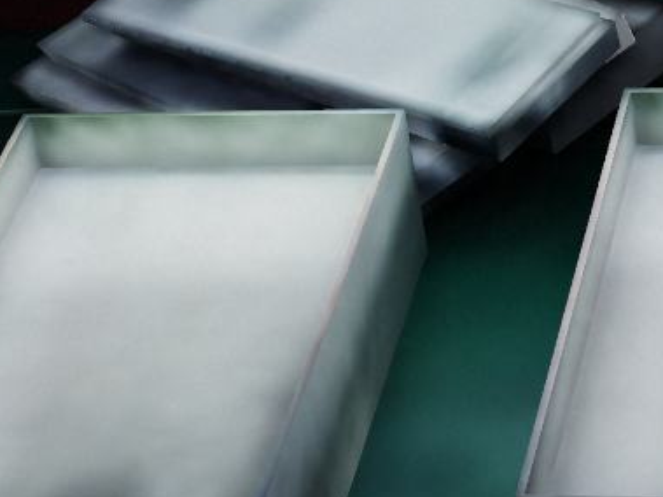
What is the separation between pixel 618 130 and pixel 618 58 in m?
0.093

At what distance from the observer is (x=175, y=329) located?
819 millimetres

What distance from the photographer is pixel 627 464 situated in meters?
0.743

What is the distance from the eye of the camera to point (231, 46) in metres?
0.923

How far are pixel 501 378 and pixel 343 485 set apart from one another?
0.202 ft

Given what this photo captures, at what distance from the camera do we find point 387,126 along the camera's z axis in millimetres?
861

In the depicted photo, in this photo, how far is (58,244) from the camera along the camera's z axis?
862 millimetres

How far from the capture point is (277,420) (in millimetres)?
779

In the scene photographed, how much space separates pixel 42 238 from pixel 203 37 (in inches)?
3.89

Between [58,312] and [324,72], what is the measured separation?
12.1 cm

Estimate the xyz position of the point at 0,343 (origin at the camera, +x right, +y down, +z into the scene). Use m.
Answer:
(-0.089, 0.026, 0.826)

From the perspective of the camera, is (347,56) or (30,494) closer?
(30,494)

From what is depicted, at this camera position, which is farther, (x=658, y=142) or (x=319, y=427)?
(x=658, y=142)

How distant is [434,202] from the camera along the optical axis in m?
0.902

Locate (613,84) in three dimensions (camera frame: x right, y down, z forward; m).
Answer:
(0.085, -0.049, 0.925)

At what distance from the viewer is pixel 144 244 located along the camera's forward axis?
85.5cm

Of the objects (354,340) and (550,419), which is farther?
(354,340)

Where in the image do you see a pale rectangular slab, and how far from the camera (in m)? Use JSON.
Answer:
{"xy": [446, 74], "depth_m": 0.888}
